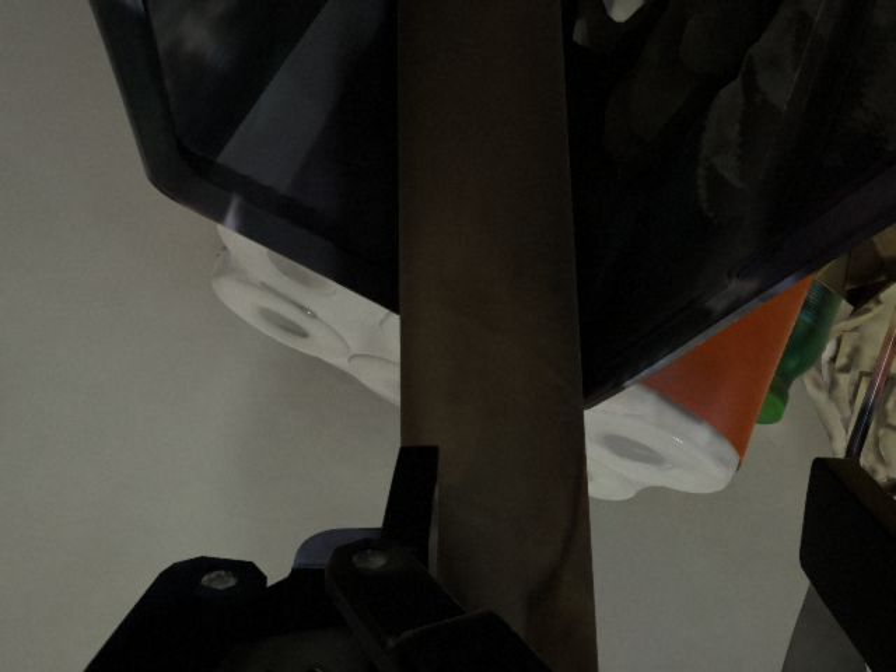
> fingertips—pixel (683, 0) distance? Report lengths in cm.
14.4 cm
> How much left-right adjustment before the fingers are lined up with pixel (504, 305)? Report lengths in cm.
1.9 cm to the left
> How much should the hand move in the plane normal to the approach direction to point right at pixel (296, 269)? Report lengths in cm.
11.8 cm to the left; 2.9 cm down
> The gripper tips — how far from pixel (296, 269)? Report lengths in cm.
34.0 cm
